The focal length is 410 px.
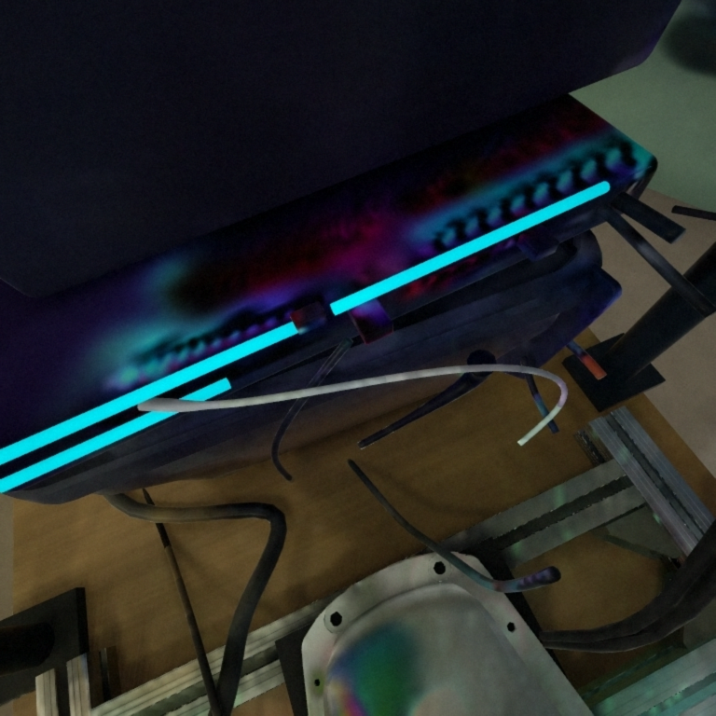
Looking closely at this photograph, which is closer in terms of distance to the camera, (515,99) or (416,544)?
(515,99)

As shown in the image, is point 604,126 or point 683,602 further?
point 604,126

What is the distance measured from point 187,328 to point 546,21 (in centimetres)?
22.3

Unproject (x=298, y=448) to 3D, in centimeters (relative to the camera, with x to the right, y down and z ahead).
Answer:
(-5.8, 8.9, 40.5)

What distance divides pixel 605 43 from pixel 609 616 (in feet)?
1.28

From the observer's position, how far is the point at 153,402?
17.8 cm

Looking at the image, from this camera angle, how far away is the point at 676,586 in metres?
0.10

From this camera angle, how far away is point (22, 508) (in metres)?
0.40

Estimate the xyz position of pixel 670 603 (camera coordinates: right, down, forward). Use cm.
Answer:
(8.0, 6.3, 10.6)

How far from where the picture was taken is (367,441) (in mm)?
259

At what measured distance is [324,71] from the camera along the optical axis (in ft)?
0.56

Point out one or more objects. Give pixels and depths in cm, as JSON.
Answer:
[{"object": "thin cord", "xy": [213, 693], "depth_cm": 26.0}]

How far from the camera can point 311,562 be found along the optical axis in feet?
1.17

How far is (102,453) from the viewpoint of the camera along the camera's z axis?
0.681ft

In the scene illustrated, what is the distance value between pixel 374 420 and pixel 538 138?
0.27 meters

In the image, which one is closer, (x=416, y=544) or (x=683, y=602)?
(x=683, y=602)

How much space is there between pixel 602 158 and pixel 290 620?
362mm

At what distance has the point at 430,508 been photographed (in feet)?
1.21
